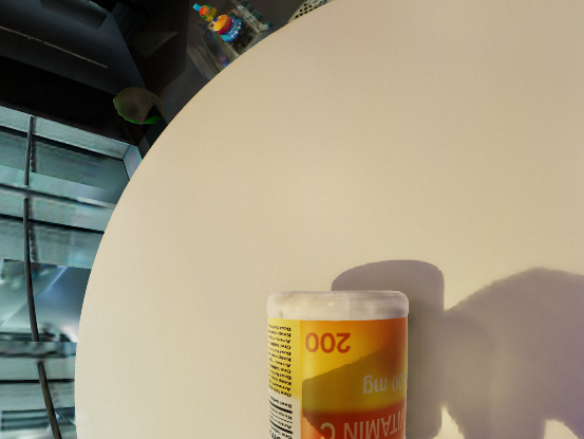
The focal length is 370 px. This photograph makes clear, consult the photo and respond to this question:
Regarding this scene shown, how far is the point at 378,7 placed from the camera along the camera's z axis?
188mm

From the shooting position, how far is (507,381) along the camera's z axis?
0.12m

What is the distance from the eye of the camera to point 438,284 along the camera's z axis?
0.474 feet

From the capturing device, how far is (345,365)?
0.367ft

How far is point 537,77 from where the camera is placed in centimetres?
12.7

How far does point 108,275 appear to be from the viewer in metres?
0.36

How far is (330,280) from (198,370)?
0.416ft

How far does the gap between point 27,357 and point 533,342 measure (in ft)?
4.79

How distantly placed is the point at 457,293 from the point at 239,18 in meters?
1.78

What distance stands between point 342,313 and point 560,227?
0.09 metres

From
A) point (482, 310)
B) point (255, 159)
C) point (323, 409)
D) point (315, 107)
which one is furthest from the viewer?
point (255, 159)

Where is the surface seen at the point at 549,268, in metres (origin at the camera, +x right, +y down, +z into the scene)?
(0.096, 0.017, 0.116)

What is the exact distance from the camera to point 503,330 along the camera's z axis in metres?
0.12

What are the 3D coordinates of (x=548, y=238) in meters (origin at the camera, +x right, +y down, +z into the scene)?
(0.097, 0.006, 0.118)

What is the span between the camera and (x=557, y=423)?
10.0cm

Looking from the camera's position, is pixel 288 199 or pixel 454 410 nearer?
pixel 454 410

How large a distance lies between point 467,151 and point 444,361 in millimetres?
89

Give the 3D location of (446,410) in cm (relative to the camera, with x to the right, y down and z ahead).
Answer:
(6.3, 7.9, 13.1)

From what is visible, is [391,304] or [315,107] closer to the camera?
[391,304]

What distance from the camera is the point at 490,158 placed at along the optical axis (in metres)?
0.14

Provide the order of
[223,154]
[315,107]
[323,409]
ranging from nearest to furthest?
[323,409] < [315,107] < [223,154]

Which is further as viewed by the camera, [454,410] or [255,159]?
[255,159]
